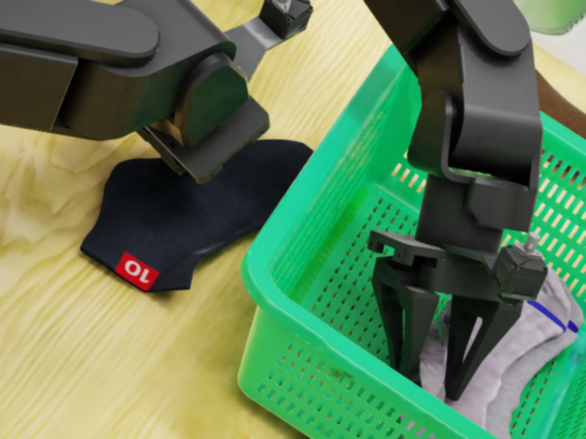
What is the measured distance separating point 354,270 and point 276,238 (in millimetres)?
196

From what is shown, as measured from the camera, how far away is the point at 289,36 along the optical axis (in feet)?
4.899

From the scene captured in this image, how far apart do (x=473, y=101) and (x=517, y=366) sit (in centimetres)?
21.6

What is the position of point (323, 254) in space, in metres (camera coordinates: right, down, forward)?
(0.021, 0.025, 1.559)

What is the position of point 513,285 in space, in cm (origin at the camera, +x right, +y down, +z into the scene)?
(13.7, 4.1, 137.7)

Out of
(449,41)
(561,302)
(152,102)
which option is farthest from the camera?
(561,302)

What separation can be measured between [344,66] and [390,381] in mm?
467

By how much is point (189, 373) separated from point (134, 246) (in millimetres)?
101

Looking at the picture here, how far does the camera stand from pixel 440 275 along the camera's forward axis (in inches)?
56.40

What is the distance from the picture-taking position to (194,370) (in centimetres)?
142.6

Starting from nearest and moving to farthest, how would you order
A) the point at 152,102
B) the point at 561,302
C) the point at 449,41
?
the point at 152,102
the point at 449,41
the point at 561,302

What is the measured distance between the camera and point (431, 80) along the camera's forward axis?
4.850 ft

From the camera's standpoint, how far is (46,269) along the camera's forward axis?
56.29 inches

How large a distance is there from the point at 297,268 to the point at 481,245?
0.419 feet

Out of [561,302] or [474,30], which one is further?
[561,302]

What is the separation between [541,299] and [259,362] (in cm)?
28.6

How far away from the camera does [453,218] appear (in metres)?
1.443

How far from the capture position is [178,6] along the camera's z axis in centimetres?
138.3

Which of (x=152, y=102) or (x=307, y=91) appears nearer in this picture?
(x=152, y=102)

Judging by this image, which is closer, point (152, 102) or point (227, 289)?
point (152, 102)

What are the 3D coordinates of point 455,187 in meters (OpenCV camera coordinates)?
(0.106, -0.021, 1.442)

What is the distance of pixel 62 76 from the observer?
131.9 centimetres

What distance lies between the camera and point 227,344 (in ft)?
4.781
